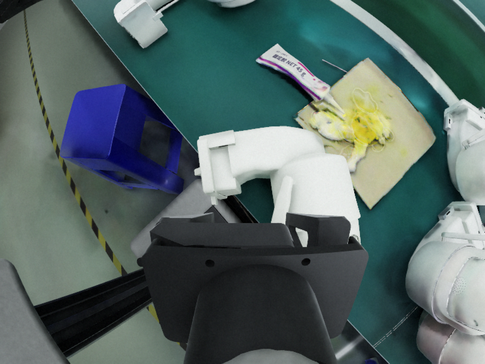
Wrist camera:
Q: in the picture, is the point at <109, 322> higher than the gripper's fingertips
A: No.
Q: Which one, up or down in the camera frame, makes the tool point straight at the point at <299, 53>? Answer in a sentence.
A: Shift up, then it points at the point at <299, 53>.
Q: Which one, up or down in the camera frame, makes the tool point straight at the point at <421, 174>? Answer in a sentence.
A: Shift up, then it points at the point at <421, 174>.
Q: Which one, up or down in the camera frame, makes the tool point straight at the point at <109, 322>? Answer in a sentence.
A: Shift down, then it points at the point at <109, 322>.
